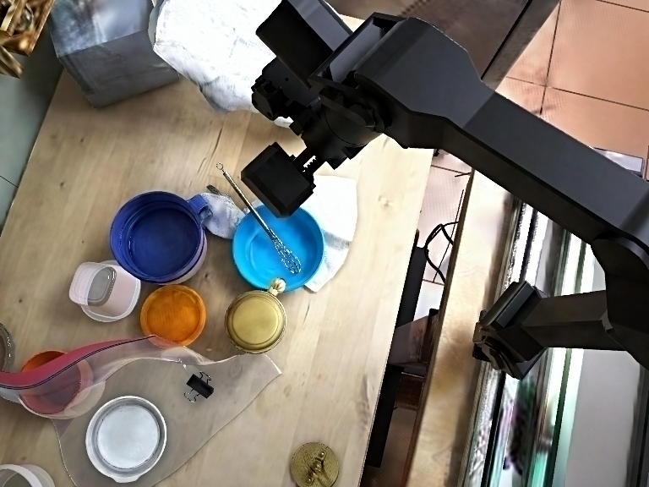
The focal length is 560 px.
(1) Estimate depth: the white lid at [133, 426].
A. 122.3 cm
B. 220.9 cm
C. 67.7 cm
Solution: C. 67.7 cm
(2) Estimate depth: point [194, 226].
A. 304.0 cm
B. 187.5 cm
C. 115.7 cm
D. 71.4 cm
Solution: D. 71.4 cm
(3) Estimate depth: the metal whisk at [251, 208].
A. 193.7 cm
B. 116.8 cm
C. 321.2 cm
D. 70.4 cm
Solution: D. 70.4 cm
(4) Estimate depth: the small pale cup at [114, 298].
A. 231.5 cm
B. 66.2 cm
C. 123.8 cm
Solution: B. 66.2 cm
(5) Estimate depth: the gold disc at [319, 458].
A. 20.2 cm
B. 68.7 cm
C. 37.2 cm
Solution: B. 68.7 cm
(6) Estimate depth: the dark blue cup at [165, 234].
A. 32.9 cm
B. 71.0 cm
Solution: B. 71.0 cm
